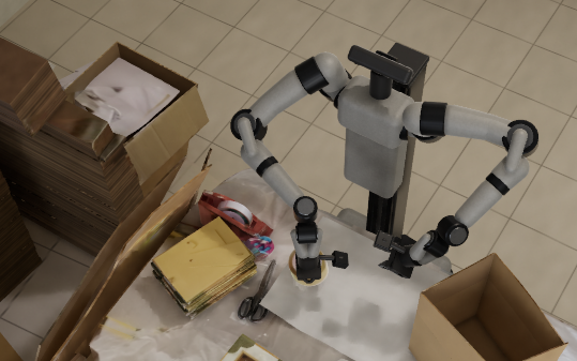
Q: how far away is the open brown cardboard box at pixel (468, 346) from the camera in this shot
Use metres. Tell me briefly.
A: Maybe 2.21 m.
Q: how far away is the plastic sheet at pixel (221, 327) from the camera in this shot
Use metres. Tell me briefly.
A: Maybe 2.61 m.
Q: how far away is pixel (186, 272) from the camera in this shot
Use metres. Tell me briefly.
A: Maybe 2.60 m.
